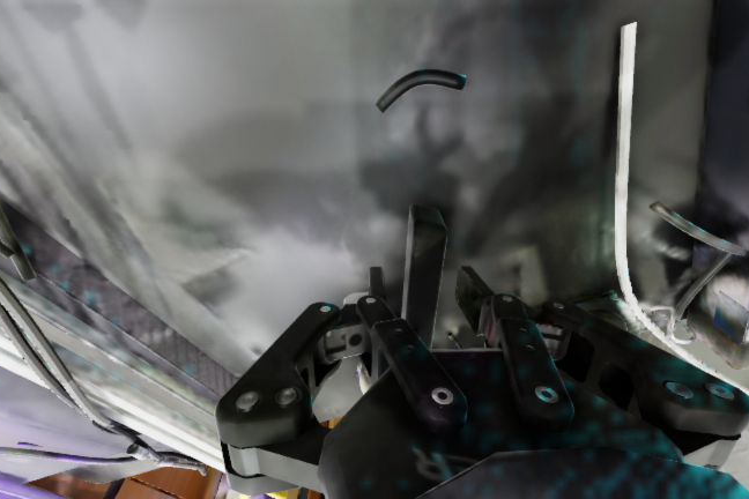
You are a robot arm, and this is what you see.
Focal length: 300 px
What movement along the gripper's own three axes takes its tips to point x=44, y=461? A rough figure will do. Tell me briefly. Head 32 cm left, 20 cm down and 4 cm forward.
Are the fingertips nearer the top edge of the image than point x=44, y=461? Yes.
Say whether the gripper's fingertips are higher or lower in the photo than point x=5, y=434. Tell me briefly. The gripper's fingertips are higher in the photo.
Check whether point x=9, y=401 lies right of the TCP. No
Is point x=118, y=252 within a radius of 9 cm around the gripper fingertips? No
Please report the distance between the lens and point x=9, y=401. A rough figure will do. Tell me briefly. It's about 22 cm away.
